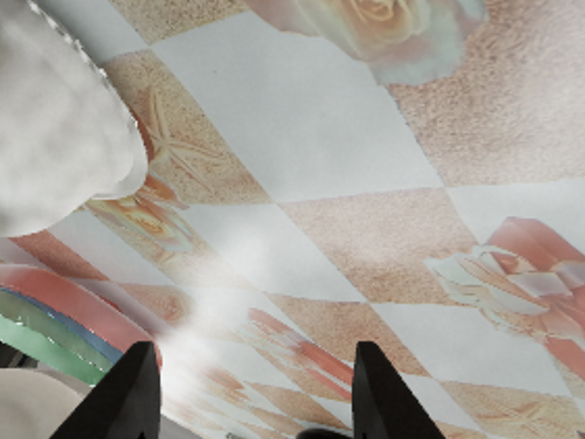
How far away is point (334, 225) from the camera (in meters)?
0.222

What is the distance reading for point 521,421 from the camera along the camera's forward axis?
0.304m

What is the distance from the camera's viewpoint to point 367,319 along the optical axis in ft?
0.908

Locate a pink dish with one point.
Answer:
[125,338]

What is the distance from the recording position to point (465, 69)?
146 millimetres

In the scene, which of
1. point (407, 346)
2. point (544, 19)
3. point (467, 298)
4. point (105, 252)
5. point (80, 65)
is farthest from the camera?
point (105, 252)

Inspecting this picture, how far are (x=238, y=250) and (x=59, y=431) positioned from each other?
19.7 cm

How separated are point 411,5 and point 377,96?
29 mm

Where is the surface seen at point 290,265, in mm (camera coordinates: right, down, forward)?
(-1, 19, 262)

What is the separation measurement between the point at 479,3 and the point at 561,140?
4.0 cm

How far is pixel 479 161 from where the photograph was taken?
16.8cm

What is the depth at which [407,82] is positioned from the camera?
0.156 meters

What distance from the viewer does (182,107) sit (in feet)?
0.670

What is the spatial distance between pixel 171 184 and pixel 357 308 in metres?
0.094

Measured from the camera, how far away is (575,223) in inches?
6.74

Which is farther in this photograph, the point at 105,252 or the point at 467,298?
the point at 105,252

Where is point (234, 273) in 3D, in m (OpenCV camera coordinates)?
(-0.028, 0.026, 0.302)

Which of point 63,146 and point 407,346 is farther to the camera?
point 407,346

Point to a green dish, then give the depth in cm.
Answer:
(34, 327), 38.5 cm
